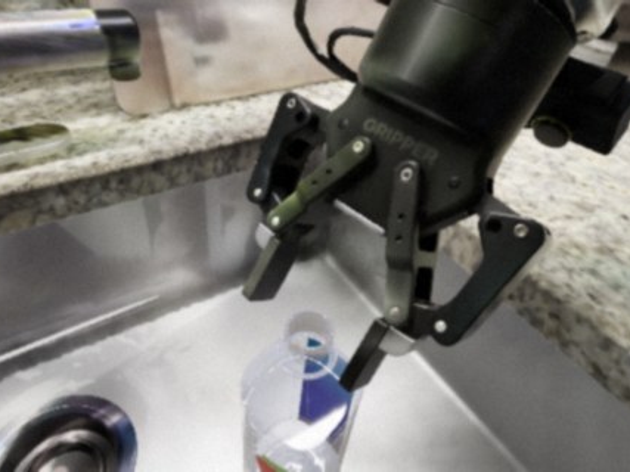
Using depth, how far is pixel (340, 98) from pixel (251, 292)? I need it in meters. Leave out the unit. 0.286
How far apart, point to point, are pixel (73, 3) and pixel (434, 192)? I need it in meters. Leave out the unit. 0.399
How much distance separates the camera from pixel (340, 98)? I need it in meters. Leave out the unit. 0.460
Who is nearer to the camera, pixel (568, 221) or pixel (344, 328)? pixel (568, 221)
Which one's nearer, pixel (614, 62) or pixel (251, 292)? pixel (251, 292)
